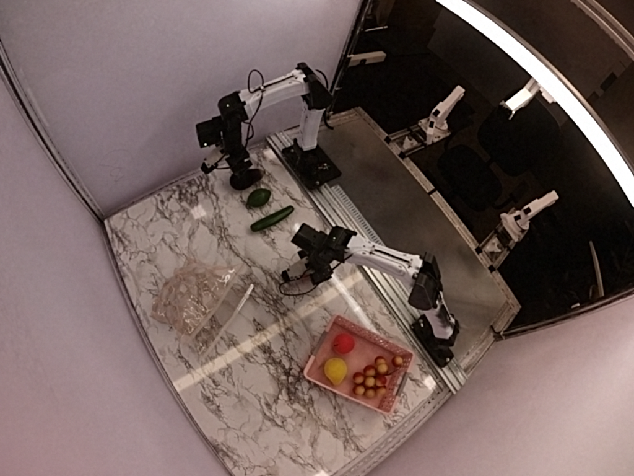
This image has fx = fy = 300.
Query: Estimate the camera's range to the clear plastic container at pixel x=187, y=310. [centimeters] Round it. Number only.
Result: 66
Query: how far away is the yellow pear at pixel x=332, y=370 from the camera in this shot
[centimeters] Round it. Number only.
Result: 80
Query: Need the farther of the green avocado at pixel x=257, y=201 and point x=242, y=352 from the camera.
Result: green avocado at pixel x=257, y=201
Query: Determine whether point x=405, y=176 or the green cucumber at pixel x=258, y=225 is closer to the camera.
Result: green cucumber at pixel x=258, y=225
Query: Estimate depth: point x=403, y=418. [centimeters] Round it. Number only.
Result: 82
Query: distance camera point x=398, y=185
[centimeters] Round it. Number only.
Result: 123
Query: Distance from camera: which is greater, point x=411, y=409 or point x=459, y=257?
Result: point x=459, y=257
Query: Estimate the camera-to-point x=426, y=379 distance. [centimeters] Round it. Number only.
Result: 89
